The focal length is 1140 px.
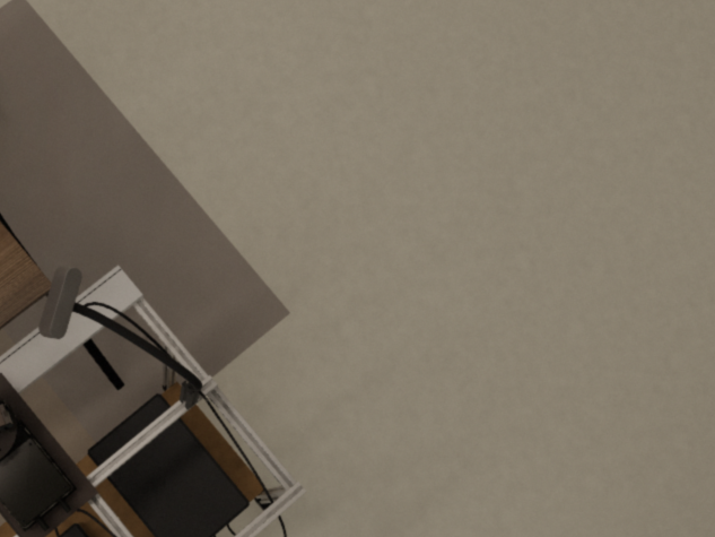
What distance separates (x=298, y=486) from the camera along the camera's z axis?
1.718 m

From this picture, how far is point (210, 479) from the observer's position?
1937 millimetres

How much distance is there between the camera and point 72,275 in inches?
54.01

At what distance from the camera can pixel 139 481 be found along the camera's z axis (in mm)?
1917

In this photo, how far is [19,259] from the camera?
1717 millimetres

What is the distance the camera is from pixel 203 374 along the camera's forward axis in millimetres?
1749

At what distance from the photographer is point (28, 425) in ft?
5.460

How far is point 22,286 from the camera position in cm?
170.9

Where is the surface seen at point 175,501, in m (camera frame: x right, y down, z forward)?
(-0.308, 0.396, 1.920)

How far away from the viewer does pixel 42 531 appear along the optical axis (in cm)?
163.6
